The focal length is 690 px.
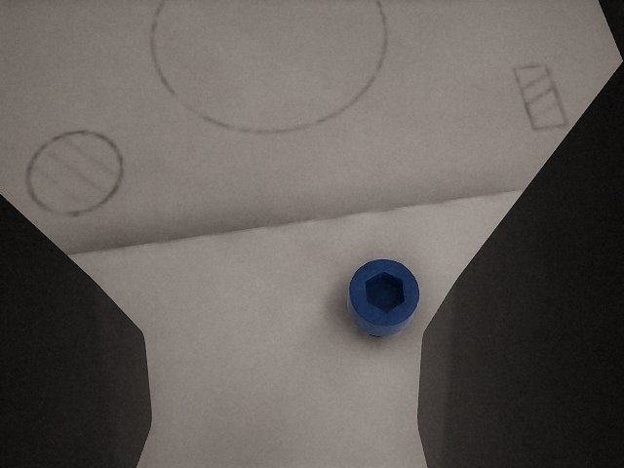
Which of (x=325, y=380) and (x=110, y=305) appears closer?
(x=110, y=305)

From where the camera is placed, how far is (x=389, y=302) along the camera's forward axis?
0.418 ft

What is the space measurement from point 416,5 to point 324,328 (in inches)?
3.84

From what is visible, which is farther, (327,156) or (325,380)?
(327,156)

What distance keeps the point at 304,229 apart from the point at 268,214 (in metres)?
0.019

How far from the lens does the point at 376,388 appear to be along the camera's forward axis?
131 millimetres

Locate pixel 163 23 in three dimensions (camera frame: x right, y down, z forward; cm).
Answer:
(-3.9, -5.6, 18.3)

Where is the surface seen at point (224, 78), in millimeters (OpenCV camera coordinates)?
(-22, -40, 176)

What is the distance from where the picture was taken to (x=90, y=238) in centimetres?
15.8

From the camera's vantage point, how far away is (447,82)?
0.575 feet

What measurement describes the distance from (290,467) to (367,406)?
0.018 m

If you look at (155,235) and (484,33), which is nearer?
(155,235)

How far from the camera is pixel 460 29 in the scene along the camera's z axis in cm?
18.2

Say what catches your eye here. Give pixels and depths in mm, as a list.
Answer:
- small blue fastener (380, 311): 122 mm

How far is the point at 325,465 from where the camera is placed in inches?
4.94

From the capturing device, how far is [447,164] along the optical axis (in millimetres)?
166

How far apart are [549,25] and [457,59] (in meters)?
0.027

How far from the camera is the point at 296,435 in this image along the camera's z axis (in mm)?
128
